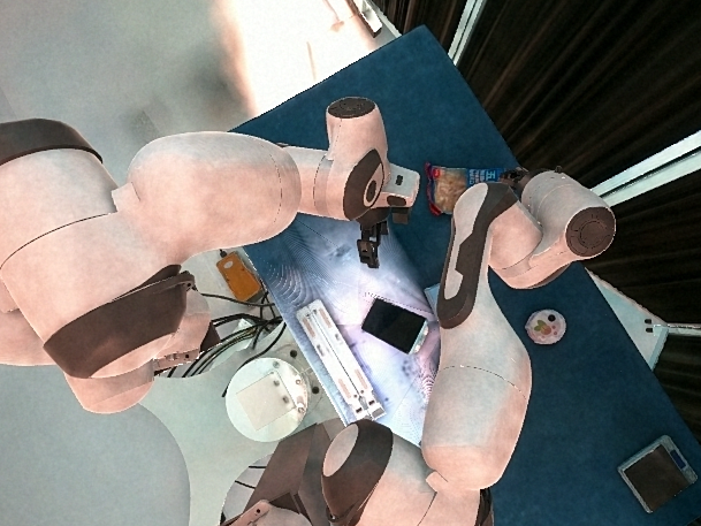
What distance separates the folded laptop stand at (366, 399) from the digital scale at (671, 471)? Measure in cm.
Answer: Approximately 62.6 cm
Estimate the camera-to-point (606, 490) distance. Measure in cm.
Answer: Approximately 99.2 cm
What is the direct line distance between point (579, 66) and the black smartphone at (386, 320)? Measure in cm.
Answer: Approximately 69.3 cm
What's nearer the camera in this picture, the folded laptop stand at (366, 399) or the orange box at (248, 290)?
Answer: The folded laptop stand
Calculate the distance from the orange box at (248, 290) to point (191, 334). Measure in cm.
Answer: Approximately 81.4 cm
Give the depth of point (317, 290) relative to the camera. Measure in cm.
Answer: Approximately 102.8 cm
